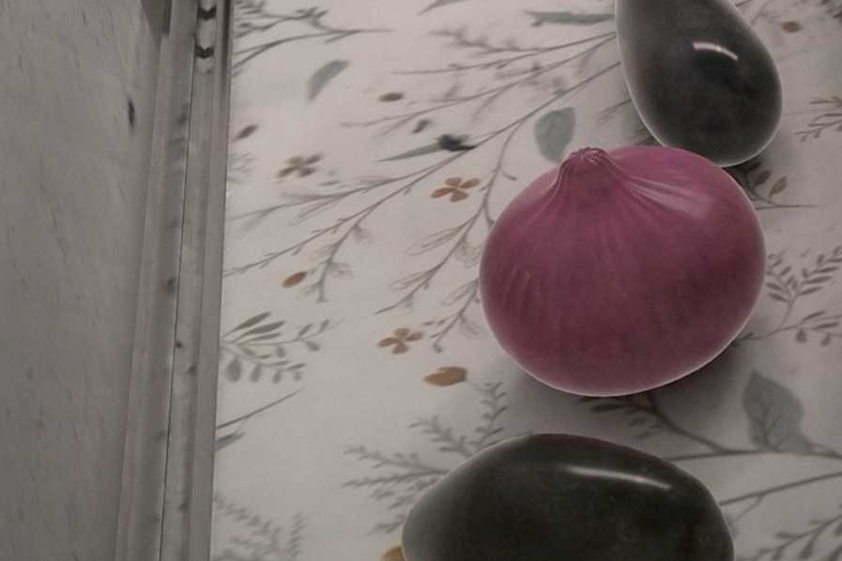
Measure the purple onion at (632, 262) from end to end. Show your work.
True span ≈ 7.5 cm
Edge pixels: (506, 353), (739, 186)
Apparent span = √((739 − 506)² + (353 − 186)²) = 287 px
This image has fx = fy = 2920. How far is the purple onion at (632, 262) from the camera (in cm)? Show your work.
Depth = focal length × true span ÷ apparent span = 2920 × 7.5 ÷ 287 = 76.3 cm
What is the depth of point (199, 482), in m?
0.866
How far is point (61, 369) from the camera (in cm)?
91.2
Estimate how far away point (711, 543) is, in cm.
65.6
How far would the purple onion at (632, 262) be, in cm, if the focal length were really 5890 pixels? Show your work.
Depth = focal length × true span ÷ apparent span = 5890 × 7.5 ÷ 287 = 153.9 cm
